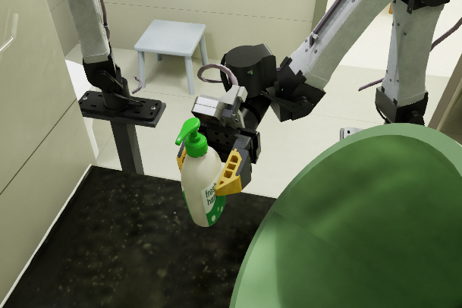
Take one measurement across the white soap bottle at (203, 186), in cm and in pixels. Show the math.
Physical size: about 4.6 cm
Endpoints: (182, 188), (216, 185)
Size in pixels = sqrt((216 - 182)^2 + (188 - 185)^2) = 34 px
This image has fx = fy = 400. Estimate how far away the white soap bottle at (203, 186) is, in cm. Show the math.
Depth = focal length * physical size / size in pixels = 400 * 4.6 / 34 = 54.1 cm
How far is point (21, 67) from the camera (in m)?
0.60
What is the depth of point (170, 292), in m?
0.65
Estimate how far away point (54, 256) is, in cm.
70.0
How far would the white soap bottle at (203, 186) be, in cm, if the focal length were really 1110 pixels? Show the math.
Depth = focal length * physical size / size in pixels = 1110 * 4.6 / 34 = 150.2 cm
